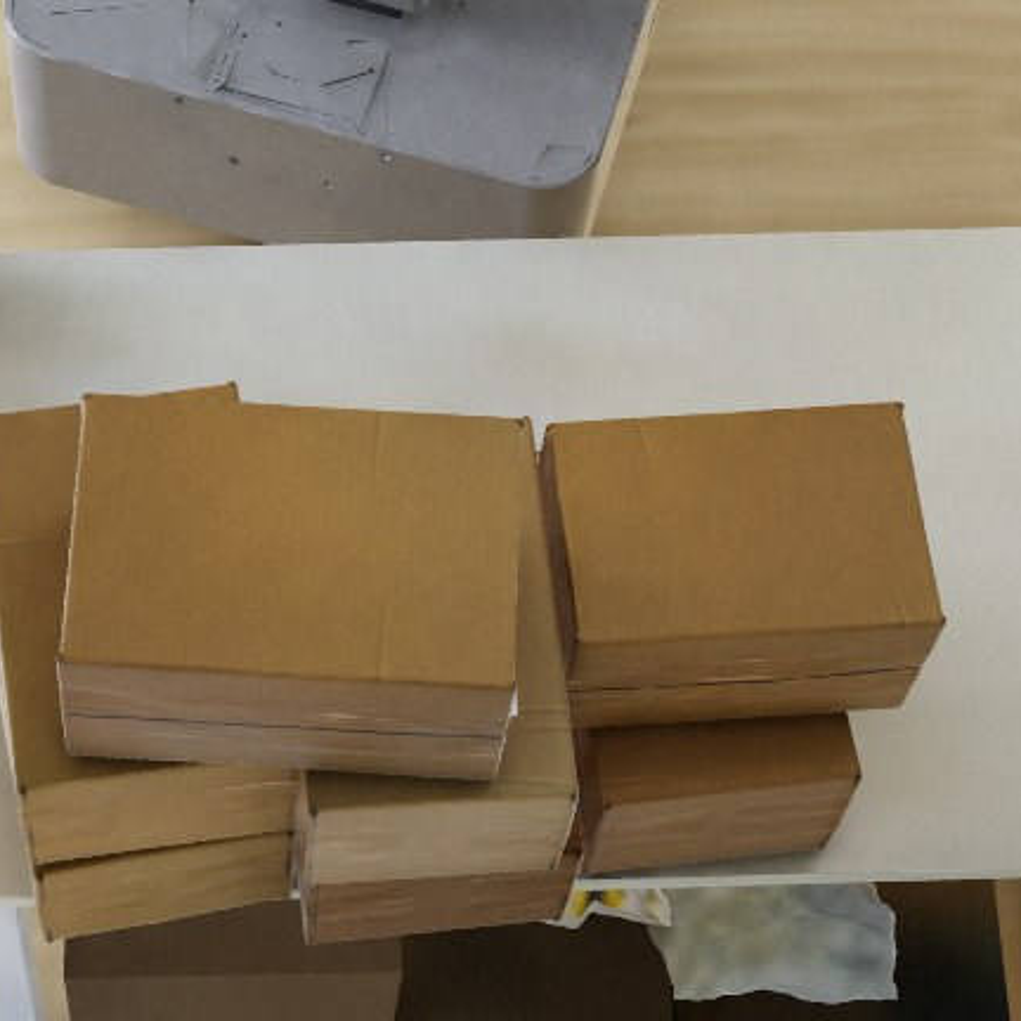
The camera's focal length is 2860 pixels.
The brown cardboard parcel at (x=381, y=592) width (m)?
0.19 m
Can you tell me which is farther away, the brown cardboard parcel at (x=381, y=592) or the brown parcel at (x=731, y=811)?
The brown parcel
